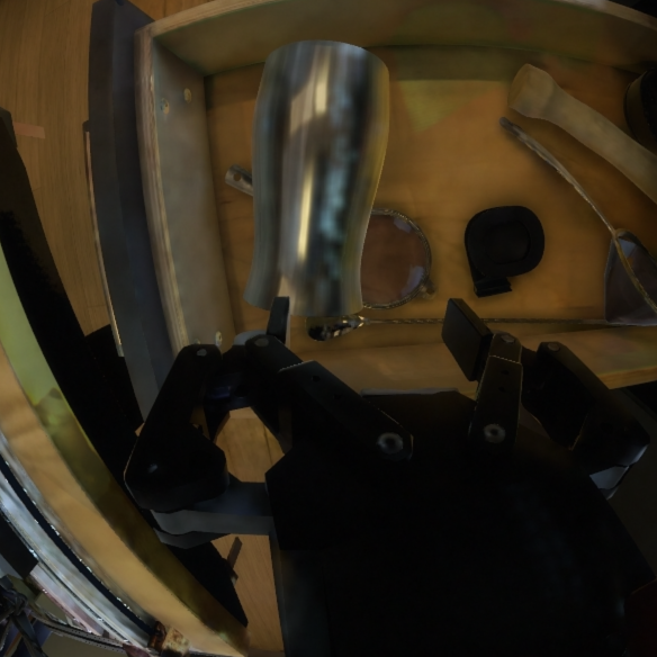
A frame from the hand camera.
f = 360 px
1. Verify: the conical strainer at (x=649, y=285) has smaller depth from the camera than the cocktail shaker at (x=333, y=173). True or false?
false
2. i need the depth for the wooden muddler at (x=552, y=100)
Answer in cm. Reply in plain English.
The wooden muddler at (x=552, y=100) sits about 18.8 cm away.
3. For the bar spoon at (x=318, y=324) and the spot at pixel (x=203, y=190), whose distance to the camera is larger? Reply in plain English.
The bar spoon at (x=318, y=324), I'd say.
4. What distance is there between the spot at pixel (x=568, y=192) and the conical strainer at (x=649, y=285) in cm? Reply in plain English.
It's about 11.9 cm.
